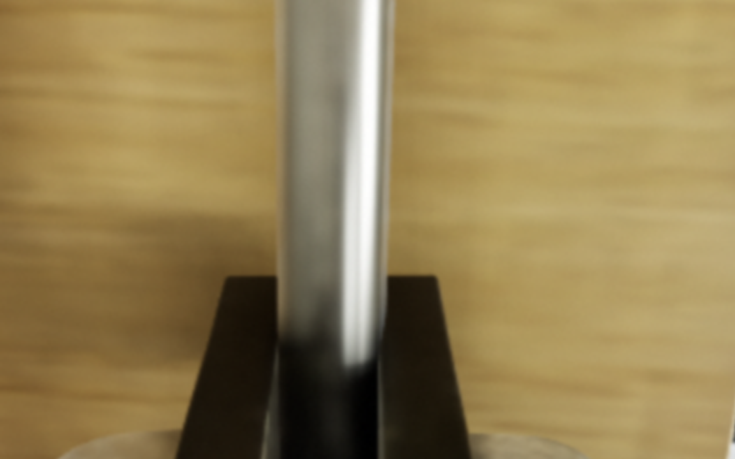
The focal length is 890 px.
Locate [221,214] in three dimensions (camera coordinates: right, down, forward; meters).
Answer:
(-0.019, -0.002, 0.118)

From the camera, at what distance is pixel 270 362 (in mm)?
84

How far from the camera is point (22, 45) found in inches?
4.56

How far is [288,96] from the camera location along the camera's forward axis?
0.260ft

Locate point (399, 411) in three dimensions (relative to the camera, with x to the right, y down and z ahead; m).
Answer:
(0.003, 0.016, 0.077)

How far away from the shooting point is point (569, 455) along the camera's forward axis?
76mm

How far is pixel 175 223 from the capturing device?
119 mm

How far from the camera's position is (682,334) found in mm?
116

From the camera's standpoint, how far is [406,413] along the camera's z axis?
77 mm

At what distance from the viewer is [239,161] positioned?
116mm

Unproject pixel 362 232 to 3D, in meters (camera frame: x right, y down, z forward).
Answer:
(0.000, 0.000, 0.081)

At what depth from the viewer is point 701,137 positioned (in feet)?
0.36
